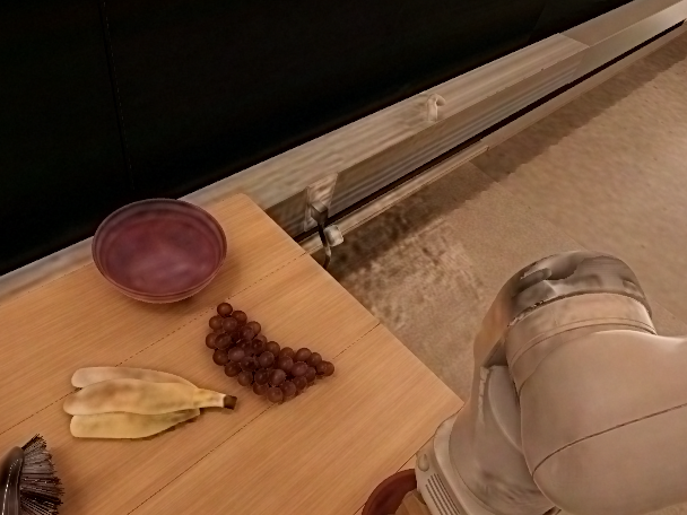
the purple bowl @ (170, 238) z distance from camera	75.2 cm.
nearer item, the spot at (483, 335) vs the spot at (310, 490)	The spot at (483, 335).
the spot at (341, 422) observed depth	65.2 cm.
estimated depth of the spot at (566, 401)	24.9 cm.
